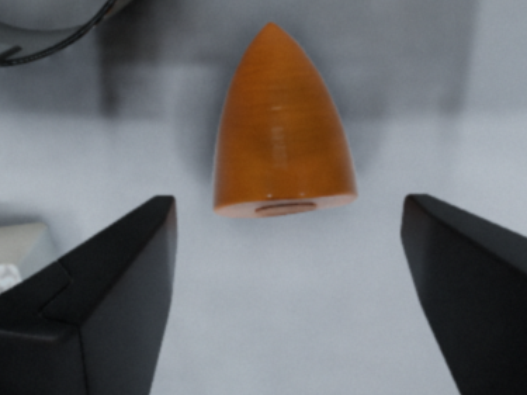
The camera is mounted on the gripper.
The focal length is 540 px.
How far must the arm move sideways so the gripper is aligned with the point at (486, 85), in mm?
right: 51
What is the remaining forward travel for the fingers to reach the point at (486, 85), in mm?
34
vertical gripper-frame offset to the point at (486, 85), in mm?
up: 19
